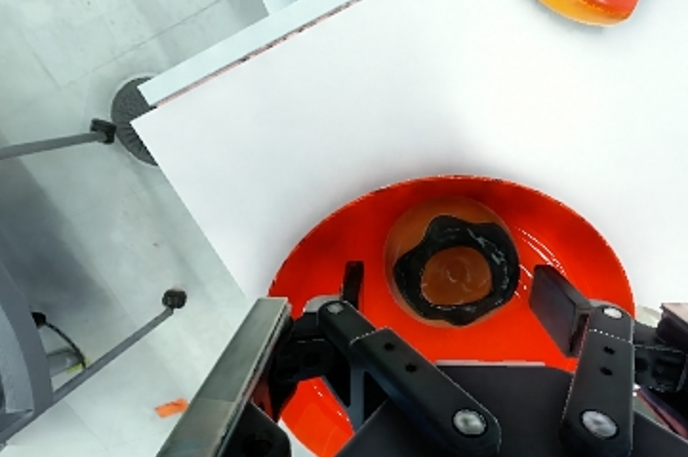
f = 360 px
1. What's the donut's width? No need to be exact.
Edge to edge, the donut spans 0.06 m.
